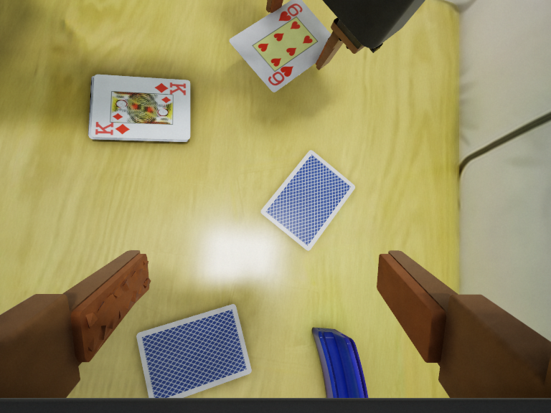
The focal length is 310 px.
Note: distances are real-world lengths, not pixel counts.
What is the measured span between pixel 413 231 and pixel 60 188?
34.4cm

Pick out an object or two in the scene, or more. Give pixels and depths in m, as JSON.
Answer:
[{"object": "blue curved card holder", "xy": [341, 355], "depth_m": 0.273}]

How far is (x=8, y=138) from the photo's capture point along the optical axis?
0.276 meters

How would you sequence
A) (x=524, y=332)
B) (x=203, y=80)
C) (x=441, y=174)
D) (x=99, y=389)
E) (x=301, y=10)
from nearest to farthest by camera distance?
(x=524, y=332) < (x=99, y=389) < (x=301, y=10) < (x=203, y=80) < (x=441, y=174)

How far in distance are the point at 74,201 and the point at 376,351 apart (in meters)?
0.312

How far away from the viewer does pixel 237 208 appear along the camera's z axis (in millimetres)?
303

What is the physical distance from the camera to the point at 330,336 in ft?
0.912

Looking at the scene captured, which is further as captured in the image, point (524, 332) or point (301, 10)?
point (301, 10)

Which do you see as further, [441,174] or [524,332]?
[441,174]

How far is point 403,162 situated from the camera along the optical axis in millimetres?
348

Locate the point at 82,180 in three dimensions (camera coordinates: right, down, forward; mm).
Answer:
(-173, -23, 282)

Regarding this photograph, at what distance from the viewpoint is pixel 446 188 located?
1.155 feet

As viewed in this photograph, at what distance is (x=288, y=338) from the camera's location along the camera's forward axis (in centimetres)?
29.1

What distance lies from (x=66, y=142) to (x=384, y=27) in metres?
0.278

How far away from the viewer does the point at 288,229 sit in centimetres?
30.7

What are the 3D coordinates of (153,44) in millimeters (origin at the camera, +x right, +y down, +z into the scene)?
(-123, -164, 317)

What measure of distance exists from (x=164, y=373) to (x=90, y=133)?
0.221 meters

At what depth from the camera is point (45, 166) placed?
27.8 cm
